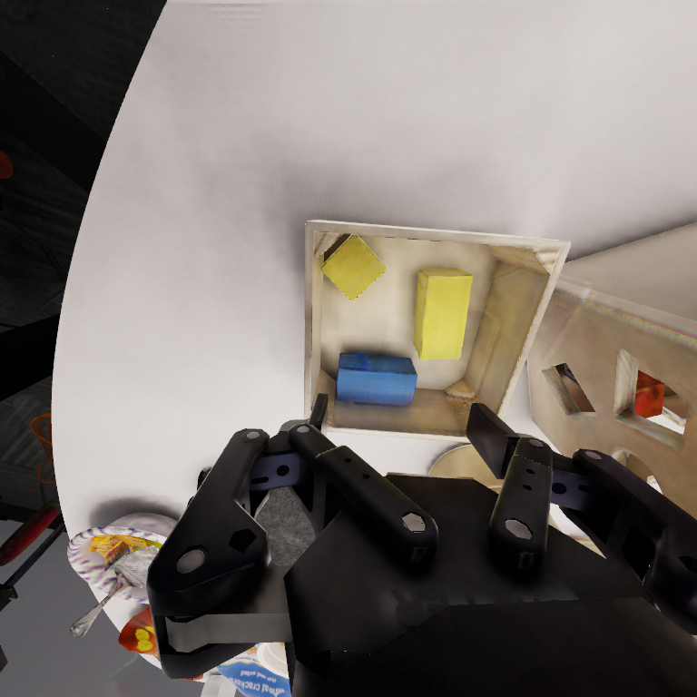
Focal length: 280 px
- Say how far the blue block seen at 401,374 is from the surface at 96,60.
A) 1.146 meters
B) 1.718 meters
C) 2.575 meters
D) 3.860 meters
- A
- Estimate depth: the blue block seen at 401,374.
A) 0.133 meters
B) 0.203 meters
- B
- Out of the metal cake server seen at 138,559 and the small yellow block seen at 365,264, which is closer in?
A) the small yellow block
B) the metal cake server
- A
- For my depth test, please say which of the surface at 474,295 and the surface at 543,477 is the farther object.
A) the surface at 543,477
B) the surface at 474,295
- B
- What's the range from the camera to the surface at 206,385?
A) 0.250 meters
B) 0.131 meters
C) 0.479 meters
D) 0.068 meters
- A
